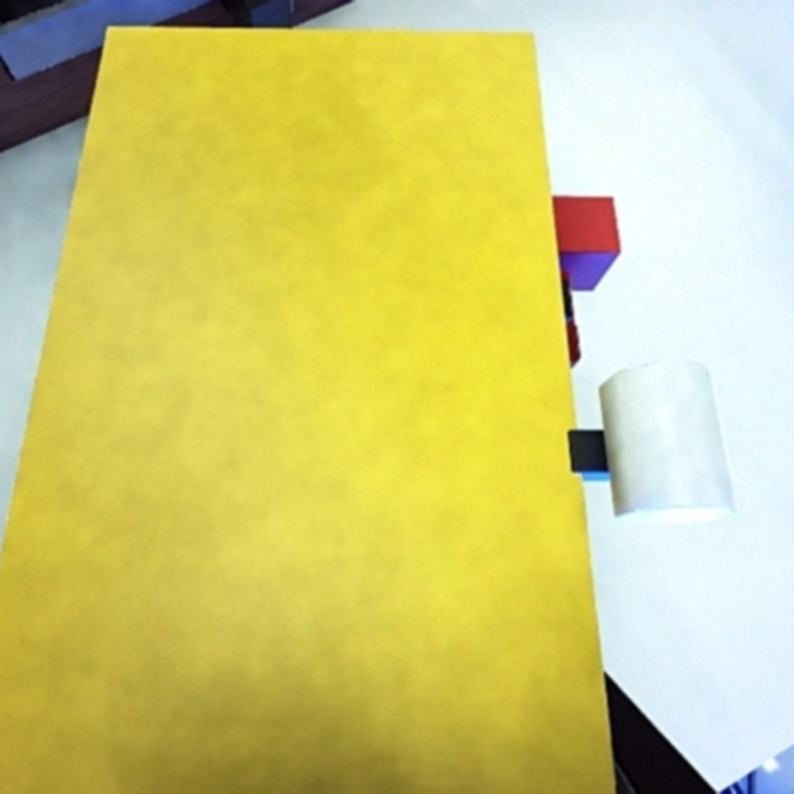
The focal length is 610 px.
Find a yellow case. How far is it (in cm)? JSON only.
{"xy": [296, 483], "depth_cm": 8.0}
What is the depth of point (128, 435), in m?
0.08
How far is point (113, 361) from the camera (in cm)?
8.5
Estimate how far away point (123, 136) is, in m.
0.10
